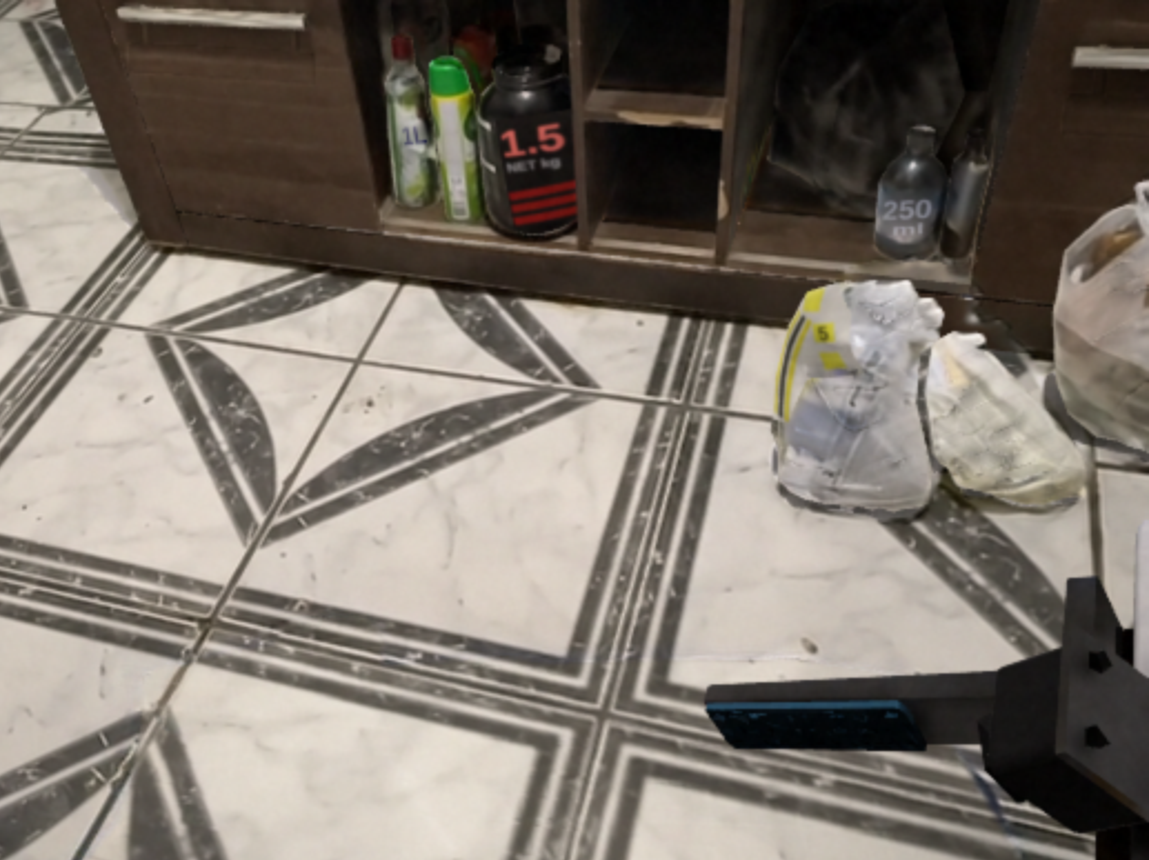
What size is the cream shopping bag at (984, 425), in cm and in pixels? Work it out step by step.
Actual size ≈ 19.7 cm
Opposite edges: (929, 359), (1048, 502)
Size in the image = √((1048 - 929)² + (502 - 359)²) = 186 px
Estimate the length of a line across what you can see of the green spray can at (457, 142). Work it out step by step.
Actual size ≈ 23.0 cm
Opposite edges: (445, 56), (469, 224)
Size in the image = √((469 - 445)² + (224 - 56)²) = 170 px
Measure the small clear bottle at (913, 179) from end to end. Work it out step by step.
Actual size ≈ 16.6 cm
Opposite edges: (906, 261), (918, 126)
Size in the image = √((918 - 906)² + (261 - 126)²) = 136 px
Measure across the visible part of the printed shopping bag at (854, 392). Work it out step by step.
Actual size ≈ 14.0 cm
Opposite edges: (775, 387), (917, 397)
Size in the image = √((917 - 775)² + (397 - 387)²) = 142 px
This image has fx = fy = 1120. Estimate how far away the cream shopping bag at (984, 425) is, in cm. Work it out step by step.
Depth = focal length × actual size / size in the image = 1120 × 19.7 / 186 = 118.6 cm
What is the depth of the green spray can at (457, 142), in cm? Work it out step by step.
Depth = focal length × actual size / size in the image = 1120 × 23.0 / 170 = 151.5 cm
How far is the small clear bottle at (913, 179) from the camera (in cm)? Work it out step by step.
Depth = focal length × actual size / size in the image = 1120 × 16.6 / 136 = 136.7 cm
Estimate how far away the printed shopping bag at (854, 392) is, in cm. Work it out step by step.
Depth = focal length × actual size / size in the image = 1120 × 14.0 / 142 = 110.4 cm
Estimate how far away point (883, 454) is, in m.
1.155
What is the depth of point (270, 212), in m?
1.636
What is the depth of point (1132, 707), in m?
0.197
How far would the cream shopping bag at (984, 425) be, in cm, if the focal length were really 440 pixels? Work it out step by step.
Depth = focal length × actual size / size in the image = 440 × 19.7 / 186 = 46.6 cm
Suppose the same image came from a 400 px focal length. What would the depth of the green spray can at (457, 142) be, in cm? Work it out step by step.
Depth = focal length × actual size / size in the image = 400 × 23.0 / 170 = 54.1 cm
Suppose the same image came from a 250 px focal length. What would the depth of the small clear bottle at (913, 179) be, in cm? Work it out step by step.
Depth = focal length × actual size / size in the image = 250 × 16.6 / 136 = 30.5 cm
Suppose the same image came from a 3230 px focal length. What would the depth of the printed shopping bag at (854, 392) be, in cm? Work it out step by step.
Depth = focal length × actual size / size in the image = 3230 × 14.0 / 142 = 318.5 cm
